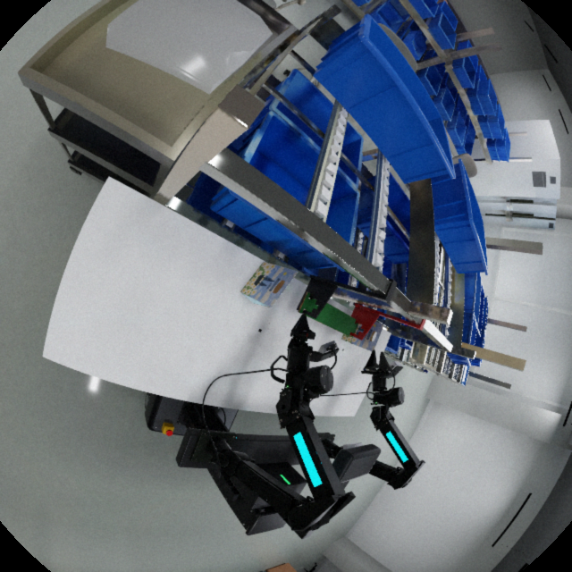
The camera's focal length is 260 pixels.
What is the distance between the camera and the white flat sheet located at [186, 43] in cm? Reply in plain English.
Estimated at 38.2 cm.
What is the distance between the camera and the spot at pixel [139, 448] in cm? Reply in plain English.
Estimated at 128.4 cm.
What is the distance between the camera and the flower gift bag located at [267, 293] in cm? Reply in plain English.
Estimated at 67.4 cm.
